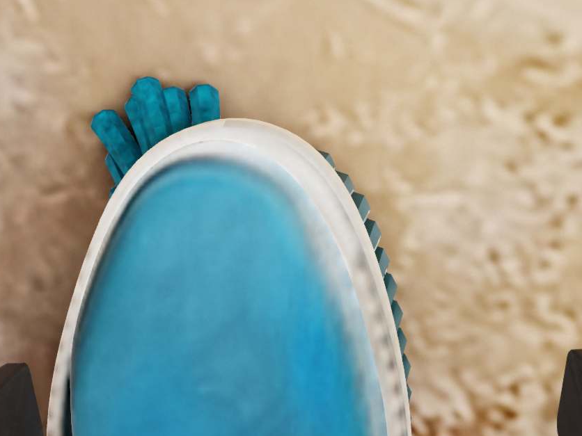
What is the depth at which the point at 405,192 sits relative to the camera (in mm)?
175

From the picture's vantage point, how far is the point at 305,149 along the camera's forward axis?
13.5 cm

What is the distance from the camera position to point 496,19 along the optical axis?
0.152 metres

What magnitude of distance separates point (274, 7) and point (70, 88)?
45 mm

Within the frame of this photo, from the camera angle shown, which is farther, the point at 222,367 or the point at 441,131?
the point at 441,131

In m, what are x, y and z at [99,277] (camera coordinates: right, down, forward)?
(-0.032, 0.010, 0.139)

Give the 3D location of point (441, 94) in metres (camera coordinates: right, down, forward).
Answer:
(0.029, -0.024, 0.163)

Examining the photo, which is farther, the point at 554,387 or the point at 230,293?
the point at 554,387

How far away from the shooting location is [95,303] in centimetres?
14.0

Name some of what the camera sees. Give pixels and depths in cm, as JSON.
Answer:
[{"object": "blue oval scrubbing brush", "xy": [223, 225], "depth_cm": 13.2}]

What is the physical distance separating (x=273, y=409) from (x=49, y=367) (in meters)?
0.078

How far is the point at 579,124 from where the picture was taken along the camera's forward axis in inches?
6.24

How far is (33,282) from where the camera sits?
0.188m

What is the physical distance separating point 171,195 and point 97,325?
0.026 metres

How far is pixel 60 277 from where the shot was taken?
18.8 centimetres

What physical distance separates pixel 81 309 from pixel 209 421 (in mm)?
29

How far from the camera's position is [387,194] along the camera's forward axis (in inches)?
6.93

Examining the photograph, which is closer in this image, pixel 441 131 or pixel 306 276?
pixel 306 276
